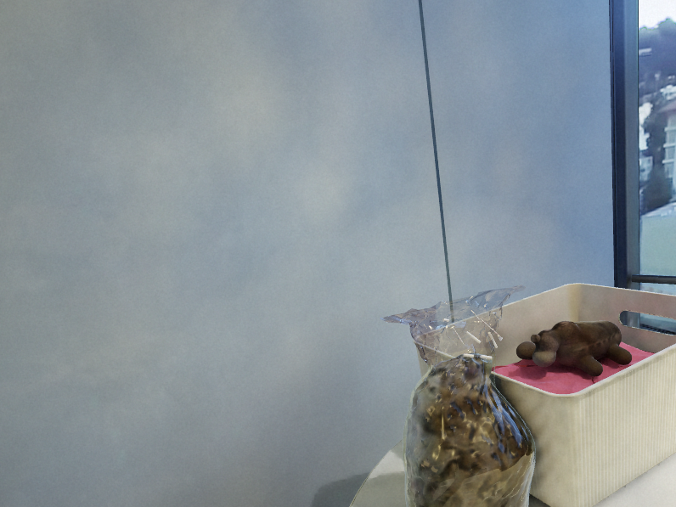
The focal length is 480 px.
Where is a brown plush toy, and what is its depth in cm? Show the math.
Pixel: (592, 345)
Edge pixels: (573, 322), (574, 366)
Span in the image = √((574 - 573)² + (366 - 322)²) = 44 px
Actual span ≈ 6.7 cm
Distance from the camera = focal length × actual span / span in the image = 480 × 6.7 / 44 = 73.1 cm
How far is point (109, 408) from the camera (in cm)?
69.9
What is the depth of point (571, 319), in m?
0.915
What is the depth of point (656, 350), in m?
0.794
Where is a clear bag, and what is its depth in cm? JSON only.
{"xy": [459, 444], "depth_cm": 52.2}
